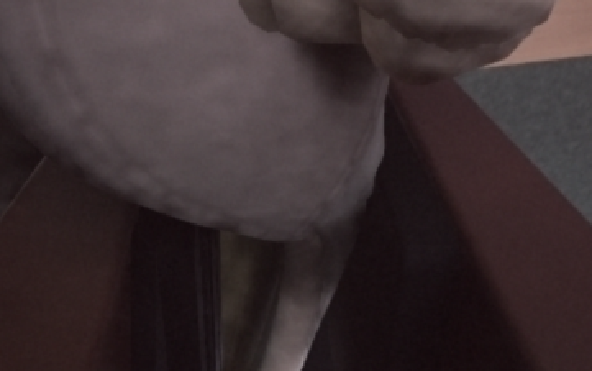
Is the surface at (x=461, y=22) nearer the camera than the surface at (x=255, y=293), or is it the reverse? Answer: the surface at (x=461, y=22)
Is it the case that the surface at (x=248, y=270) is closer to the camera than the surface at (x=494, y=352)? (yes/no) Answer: no
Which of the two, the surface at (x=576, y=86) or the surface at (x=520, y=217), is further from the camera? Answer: the surface at (x=576, y=86)
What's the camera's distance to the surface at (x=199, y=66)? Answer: approx. 2.4 cm
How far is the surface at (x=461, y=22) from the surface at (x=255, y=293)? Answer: approx. 4.7 cm
